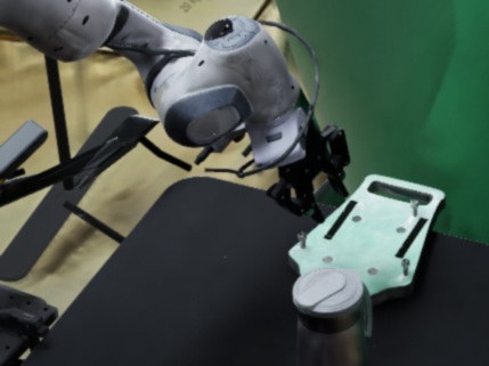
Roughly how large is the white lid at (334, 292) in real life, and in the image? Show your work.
Physical size: about 8.7 cm
Edge pixels: (293, 292), (363, 292)
Size in the image = 363 - 293 = 70 px
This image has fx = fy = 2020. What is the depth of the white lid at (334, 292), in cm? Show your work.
Distance = focal length * physical size / size in the image = 2020 * 8.7 / 70 = 251.1 cm
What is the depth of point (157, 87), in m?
2.60
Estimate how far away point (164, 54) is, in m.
2.60
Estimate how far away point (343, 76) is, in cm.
328.7
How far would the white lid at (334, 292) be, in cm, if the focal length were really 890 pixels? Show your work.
Distance = focal length * physical size / size in the image = 890 * 8.7 / 70 = 110.6 cm
